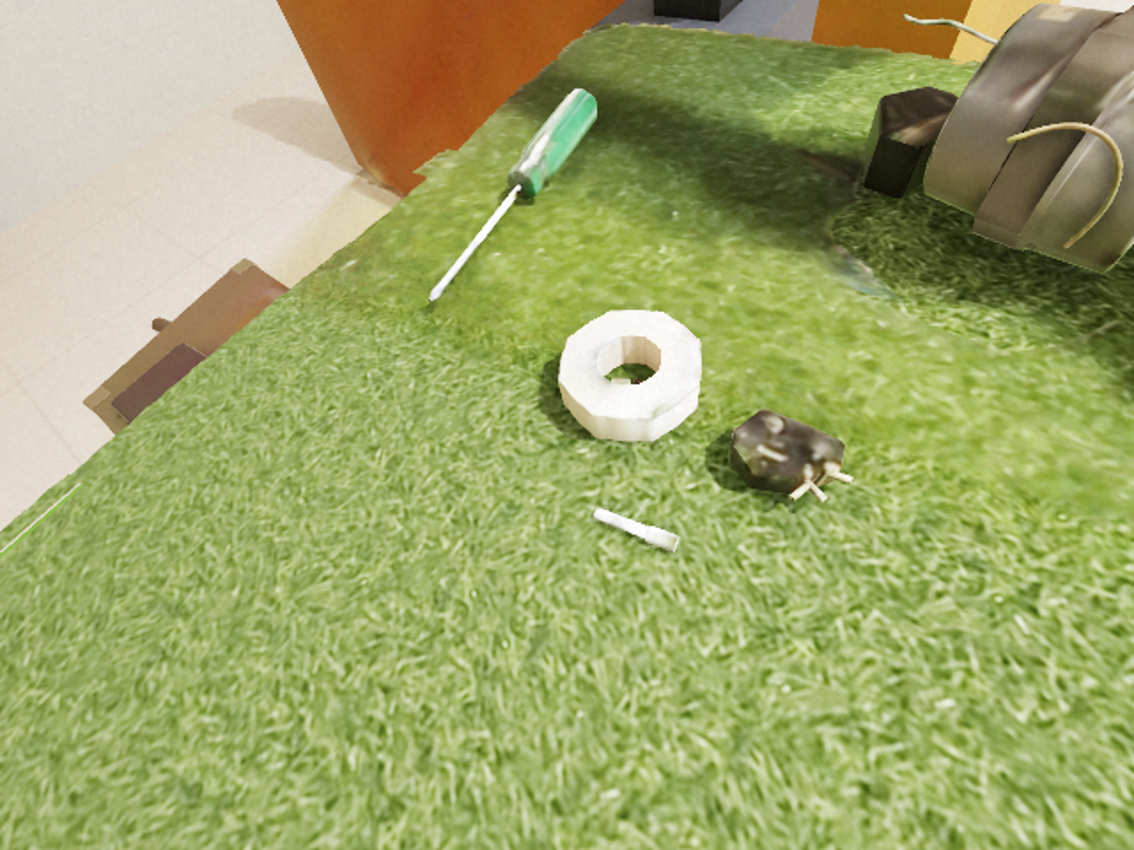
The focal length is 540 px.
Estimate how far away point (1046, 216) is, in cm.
20.4
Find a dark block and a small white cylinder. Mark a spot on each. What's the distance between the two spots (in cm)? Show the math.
Dark block: at (766, 463), depth ≈ 18.7 cm
Small white cylinder: at (640, 530), depth ≈ 19.1 cm
Gap in the image plane ≈ 4.9 cm
Depth gap = 19.1 - 18.7 = 0.4 cm
Total distance = √(gap in the image plane² + depth gap²) = √(4.9² + 0.4²) = 4.9 cm
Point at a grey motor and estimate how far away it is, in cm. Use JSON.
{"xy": [1062, 144], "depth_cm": 19.1}
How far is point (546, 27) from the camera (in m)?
0.92
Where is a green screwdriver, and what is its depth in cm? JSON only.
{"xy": [580, 110], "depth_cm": 33.1}
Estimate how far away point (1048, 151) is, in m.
0.20
